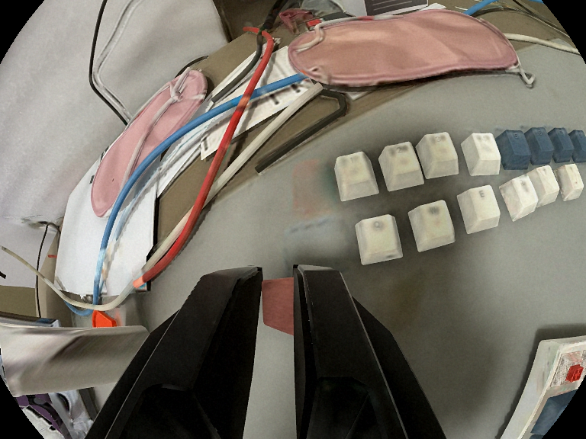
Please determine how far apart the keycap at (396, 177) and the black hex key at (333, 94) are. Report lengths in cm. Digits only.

6.5

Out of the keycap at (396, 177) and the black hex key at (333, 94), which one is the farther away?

black hex key

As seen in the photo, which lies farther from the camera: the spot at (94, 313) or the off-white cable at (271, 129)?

spot at (94, 313)

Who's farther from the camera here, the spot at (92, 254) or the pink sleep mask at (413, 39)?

spot at (92, 254)

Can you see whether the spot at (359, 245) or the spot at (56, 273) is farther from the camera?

spot at (56, 273)

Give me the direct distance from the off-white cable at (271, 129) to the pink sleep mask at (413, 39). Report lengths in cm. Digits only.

11.4

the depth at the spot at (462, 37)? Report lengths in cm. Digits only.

8.9

